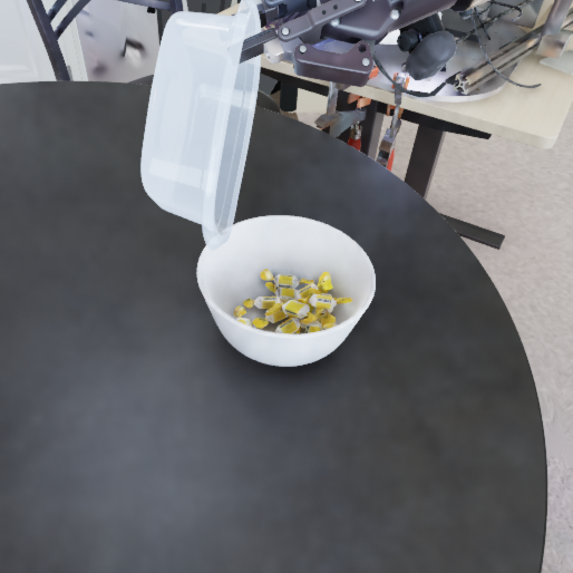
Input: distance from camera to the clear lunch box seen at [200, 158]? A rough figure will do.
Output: 35 cm
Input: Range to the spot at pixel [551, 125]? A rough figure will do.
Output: 86 cm
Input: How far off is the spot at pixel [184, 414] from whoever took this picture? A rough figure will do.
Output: 46 cm
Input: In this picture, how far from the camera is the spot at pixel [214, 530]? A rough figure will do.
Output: 39 cm
